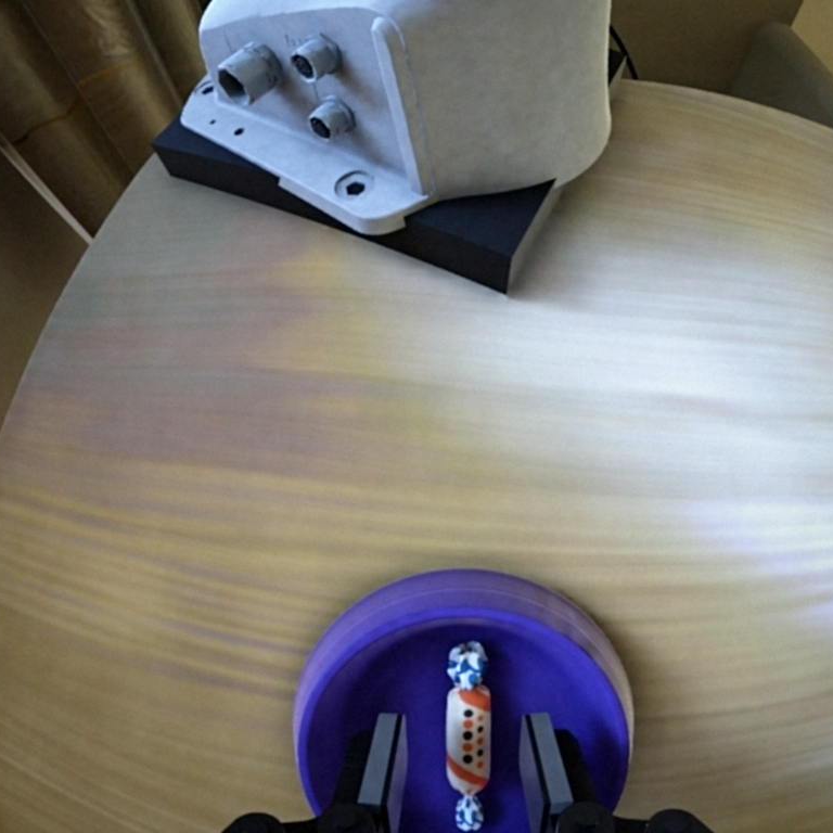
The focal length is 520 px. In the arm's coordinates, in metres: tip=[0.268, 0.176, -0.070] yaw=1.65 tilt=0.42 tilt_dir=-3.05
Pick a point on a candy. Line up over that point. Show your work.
Candy: at (463, 713)
Where the gripper would land: (463, 730)
Offset right in the image: about 0.000 m
Offset up in the image: about 0.006 m
Image right, in the arm's axes = (cos(yaw), sin(yaw)) = (cos(1.65), sin(1.65)) = (-0.079, 0.997)
Image up, in the arm's axes = (-sin(yaw), cos(yaw)) = (-0.997, -0.079)
Move = offset right * image right + offset up * image up = 0.000 * (-0.079, 0.997) + 0.006 * (-0.997, -0.079) = (-0.006, 0.000) m
New position = tip + move = (0.268, 0.176) + (-0.006, 0.000) = (0.262, 0.176) m
Distance to move = sqrt((-0.006)^2 + 0.000^2) = 0.006 m
Lined up to begin with (within 0.02 m)? 0.006 < 0.02, so yes
